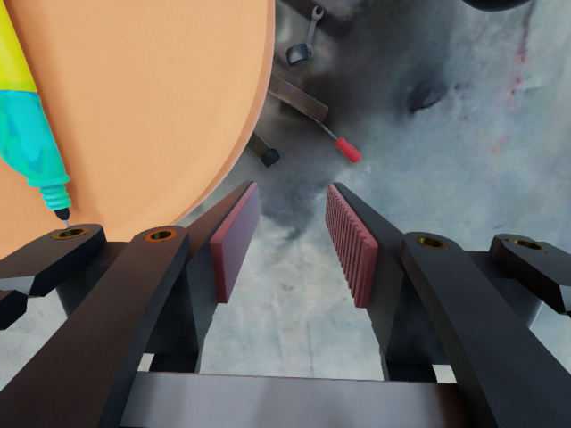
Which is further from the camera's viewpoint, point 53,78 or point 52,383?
point 53,78

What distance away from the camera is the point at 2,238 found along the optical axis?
0.150m

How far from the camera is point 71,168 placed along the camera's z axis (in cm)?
12.7

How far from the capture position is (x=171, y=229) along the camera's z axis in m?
0.051

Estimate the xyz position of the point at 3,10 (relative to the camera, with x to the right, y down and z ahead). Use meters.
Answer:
(-0.117, -0.084, 0.094)

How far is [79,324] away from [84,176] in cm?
14.0

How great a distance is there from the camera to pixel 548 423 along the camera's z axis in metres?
0.018

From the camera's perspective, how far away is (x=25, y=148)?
0.107 metres

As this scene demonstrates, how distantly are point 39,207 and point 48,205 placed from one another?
0.025 m

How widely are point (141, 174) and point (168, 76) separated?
2.14 inches

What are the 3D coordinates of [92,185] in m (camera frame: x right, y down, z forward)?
(-0.111, -0.016, 0.130)

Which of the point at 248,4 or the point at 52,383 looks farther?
the point at 248,4

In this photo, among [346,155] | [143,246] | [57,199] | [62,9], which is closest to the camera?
[143,246]

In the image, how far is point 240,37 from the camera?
0.366 ft

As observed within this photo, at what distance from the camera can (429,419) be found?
2.2 cm

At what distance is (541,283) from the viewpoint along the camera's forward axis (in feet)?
0.123
